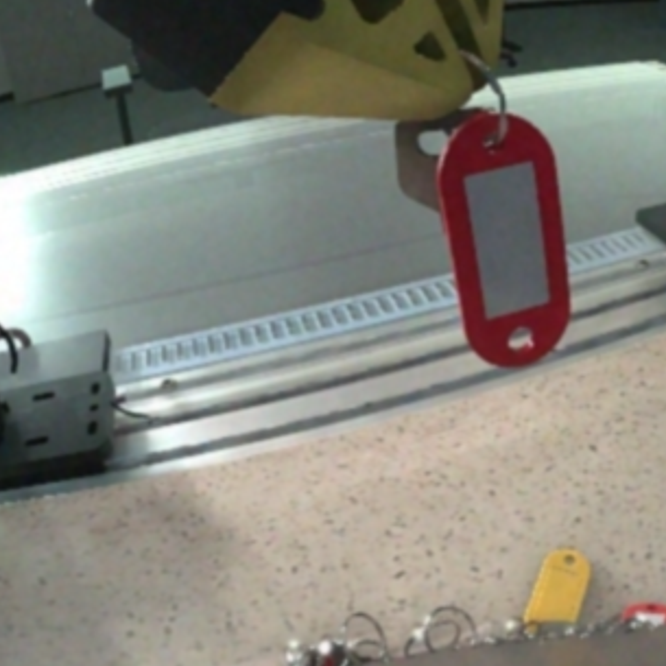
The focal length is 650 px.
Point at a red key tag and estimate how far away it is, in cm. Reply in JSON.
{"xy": [501, 219], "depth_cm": 11.4}
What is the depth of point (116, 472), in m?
0.338
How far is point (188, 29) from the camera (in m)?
0.095
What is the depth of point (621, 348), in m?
0.386
